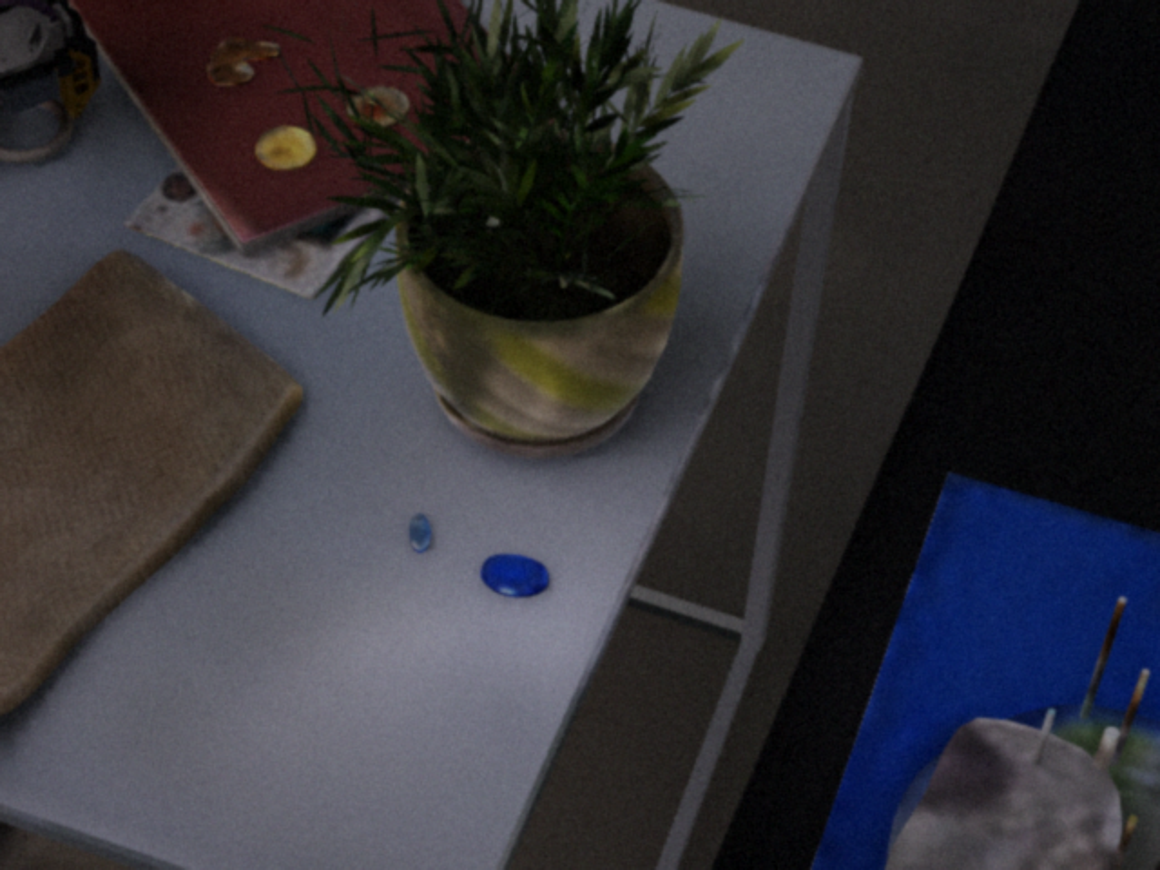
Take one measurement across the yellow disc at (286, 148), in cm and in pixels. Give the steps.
True size ≈ 4.4 cm
Endpoints: (256, 148), (317, 148)
Size in the image = 317 − 256 = 61 px
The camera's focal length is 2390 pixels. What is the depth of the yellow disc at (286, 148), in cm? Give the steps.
Distance from the camera = focal length × true size / size in the image = 2390 × 4.4 / 61 = 172.4 cm
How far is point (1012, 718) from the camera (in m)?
1.43
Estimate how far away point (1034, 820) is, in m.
1.33
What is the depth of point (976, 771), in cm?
135.5
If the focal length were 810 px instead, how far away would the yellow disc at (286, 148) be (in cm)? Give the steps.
Distance from the camera = focal length × true size / size in the image = 810 × 4.4 / 61 = 58.4 cm
